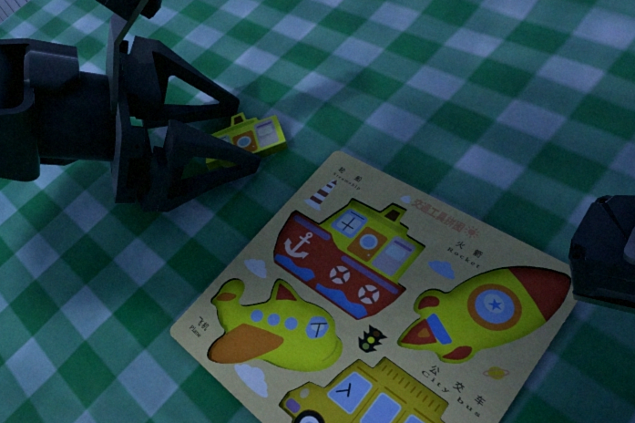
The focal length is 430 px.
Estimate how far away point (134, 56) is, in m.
0.295
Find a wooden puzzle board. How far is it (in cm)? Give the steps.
Position in the image: (312, 342)
Opposite edges: (274, 215), (498, 422)
Size in pixels = sqrt((498 - 274)^2 + (422 - 215)^2) = 305 px
Actual size ≈ 17.9 cm
Distance from the camera = focal length * actual size / size in pixels = 430 * 17.9 / 305 = 25.2 cm
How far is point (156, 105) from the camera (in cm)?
27.7
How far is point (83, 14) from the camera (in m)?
0.494
